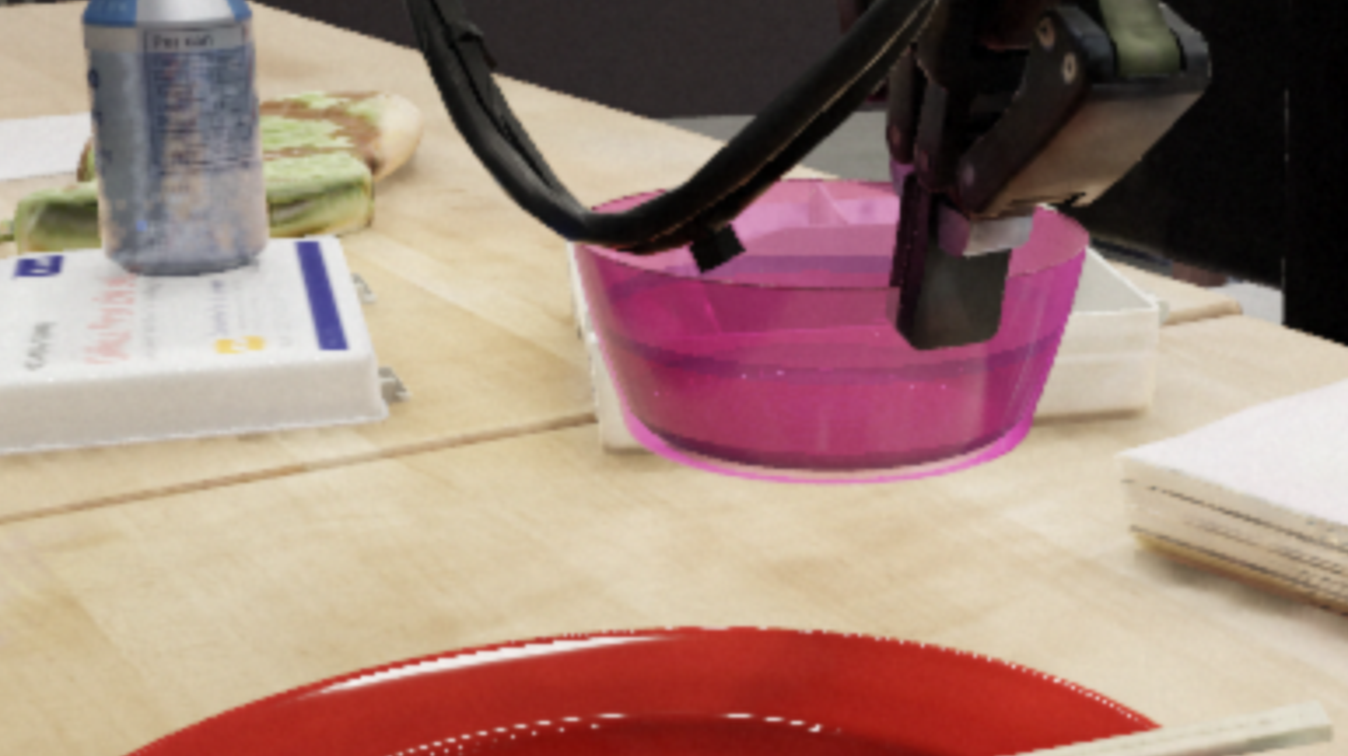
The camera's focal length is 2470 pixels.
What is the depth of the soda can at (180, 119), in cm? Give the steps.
Real size ≈ 6.5 cm
Endpoints: (91, 126), (258, 113)
Apparent size = √((258 - 91)² + (126 - 113)²) = 168 px
Depth = focal length × real size / apparent size = 2470 × 6.5 / 168 = 95.6 cm
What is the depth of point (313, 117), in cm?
135.9
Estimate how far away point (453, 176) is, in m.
1.37
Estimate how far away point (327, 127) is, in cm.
132.8
